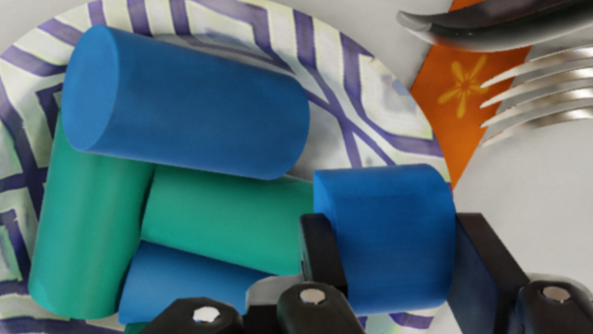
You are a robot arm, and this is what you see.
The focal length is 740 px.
> Could a parallel gripper set to 7 centimeters close around the blue block @ x=175, y=86? Yes or no?
Yes.
> What would a ruler say the blue block @ x=175, y=86 is, lengthwise? No need to be exact.
7 centimeters.
> How far into the scene is the blue half-round block @ x=380, y=213, counting from the camera? No need to be exact.
16 centimeters.
